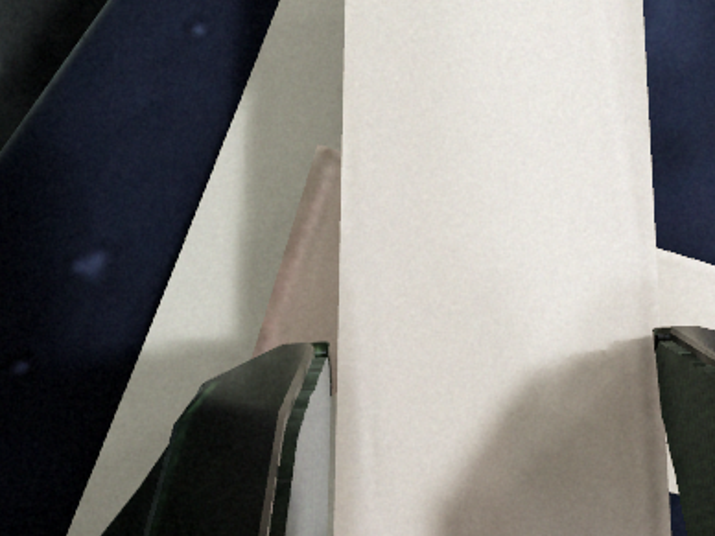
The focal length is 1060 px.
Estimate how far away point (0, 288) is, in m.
0.134
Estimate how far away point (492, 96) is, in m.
0.109
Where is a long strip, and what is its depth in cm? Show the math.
Position in the image: (509, 236)
Edges: (337, 386), (657, 386)
Size in the image = 657 - 337 = 320 px
Real size ≈ 3.1 cm
Depth = focal length * real size / size in the image = 1060 * 3.1 / 320 = 10.3 cm
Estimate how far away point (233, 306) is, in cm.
13.1
